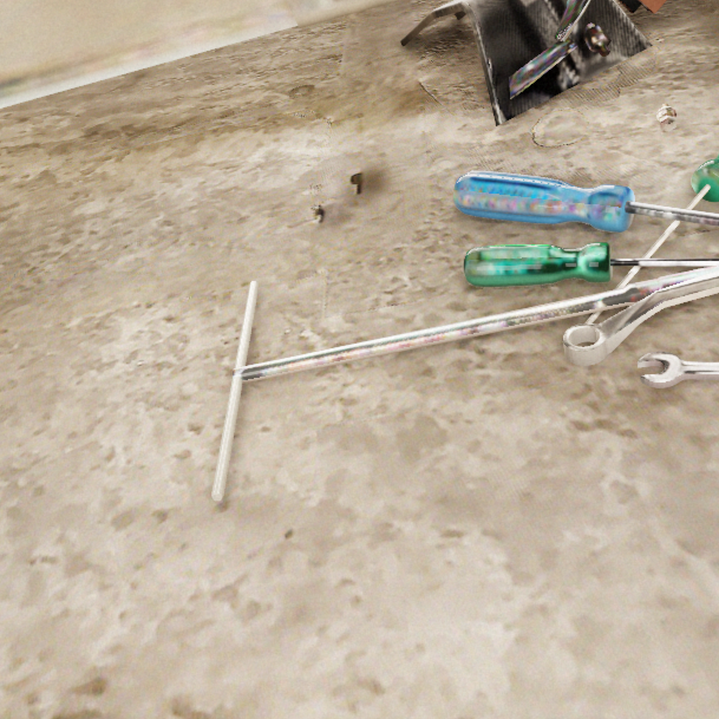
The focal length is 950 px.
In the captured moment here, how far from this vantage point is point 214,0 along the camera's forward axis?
2.002 feet

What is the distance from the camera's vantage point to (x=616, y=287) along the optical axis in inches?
22.72

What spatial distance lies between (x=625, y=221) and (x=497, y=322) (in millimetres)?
120

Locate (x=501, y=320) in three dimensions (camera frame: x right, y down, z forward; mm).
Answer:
(85, -25, 571)

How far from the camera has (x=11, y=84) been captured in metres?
0.641

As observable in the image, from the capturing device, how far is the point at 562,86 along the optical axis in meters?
0.792

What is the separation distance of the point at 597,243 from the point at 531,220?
74 millimetres

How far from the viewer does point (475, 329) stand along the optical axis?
0.574 metres

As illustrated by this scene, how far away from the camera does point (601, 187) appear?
614 mm

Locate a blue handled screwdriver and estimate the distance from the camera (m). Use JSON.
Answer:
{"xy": [479, 187], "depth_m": 0.659}

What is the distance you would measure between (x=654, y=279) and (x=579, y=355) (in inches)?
2.75

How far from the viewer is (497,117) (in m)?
0.778

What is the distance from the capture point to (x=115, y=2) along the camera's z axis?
2.036 ft

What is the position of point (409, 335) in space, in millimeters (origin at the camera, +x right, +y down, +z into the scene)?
(31, -16, 582)

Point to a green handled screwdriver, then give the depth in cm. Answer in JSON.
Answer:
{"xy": [524, 272], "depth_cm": 59.4}
